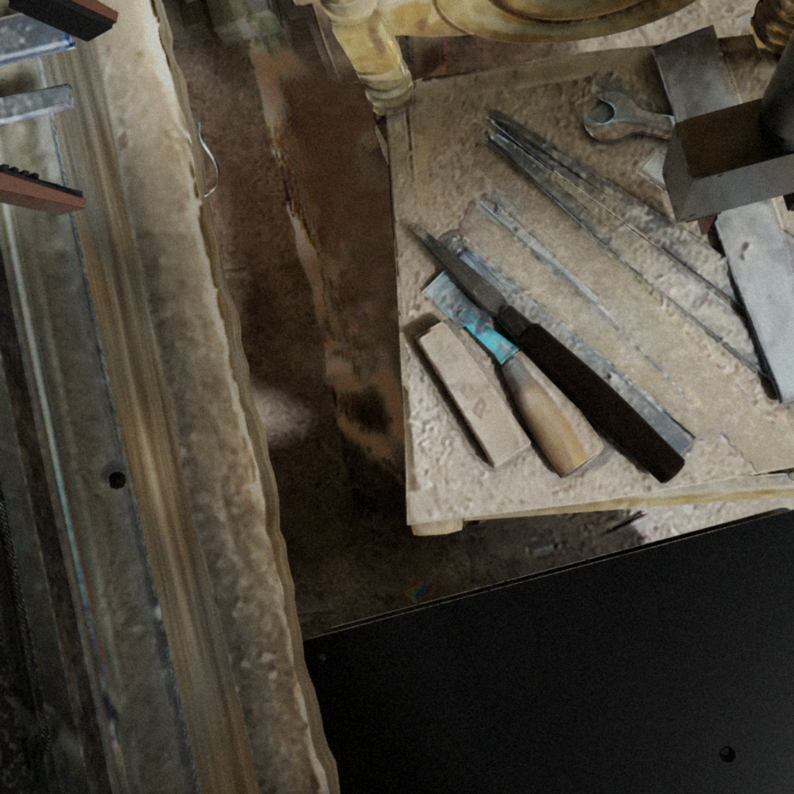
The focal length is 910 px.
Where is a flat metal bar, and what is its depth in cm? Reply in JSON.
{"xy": [723, 325], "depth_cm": 77.5}
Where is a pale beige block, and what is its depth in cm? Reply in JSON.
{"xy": [467, 378], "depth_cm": 78.6}
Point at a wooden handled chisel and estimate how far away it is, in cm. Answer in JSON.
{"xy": [561, 426], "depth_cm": 76.0}
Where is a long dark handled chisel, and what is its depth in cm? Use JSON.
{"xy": [631, 424], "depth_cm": 74.3}
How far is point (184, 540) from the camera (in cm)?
69.5
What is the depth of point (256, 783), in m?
0.692
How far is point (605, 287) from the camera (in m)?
0.803
